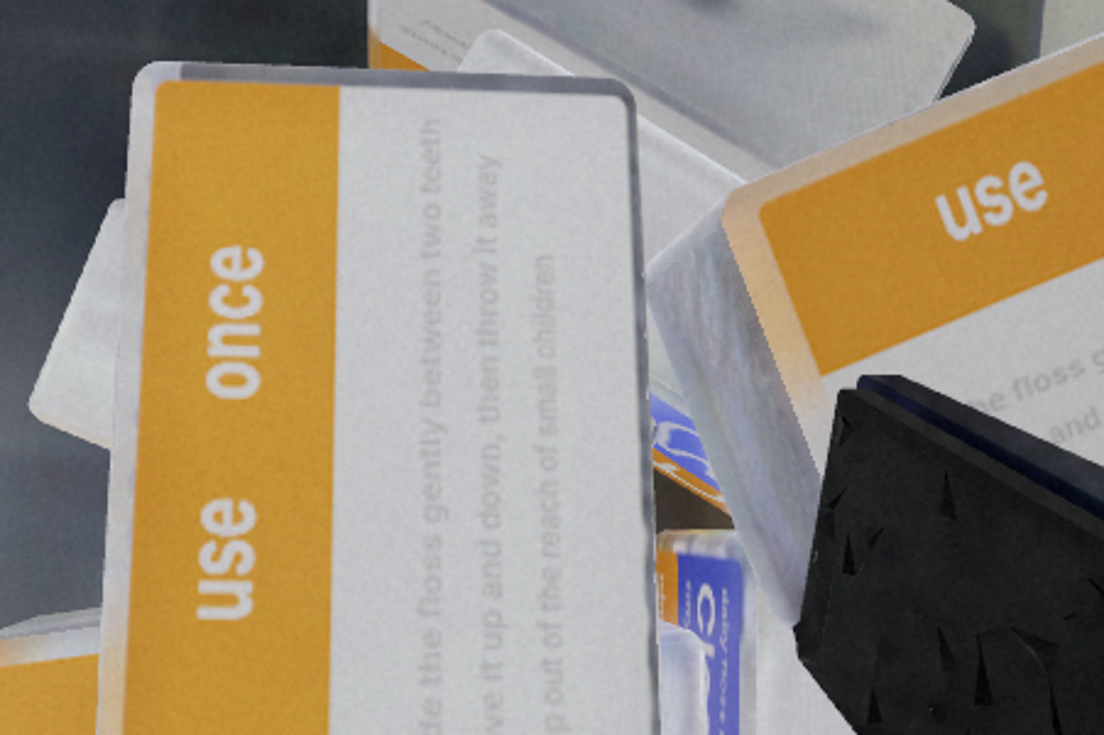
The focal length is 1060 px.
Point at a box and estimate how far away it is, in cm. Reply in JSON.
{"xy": [368, 535], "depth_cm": 10.8}
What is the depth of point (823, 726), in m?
0.153
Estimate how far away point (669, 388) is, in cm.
15.4
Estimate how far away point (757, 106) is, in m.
0.153
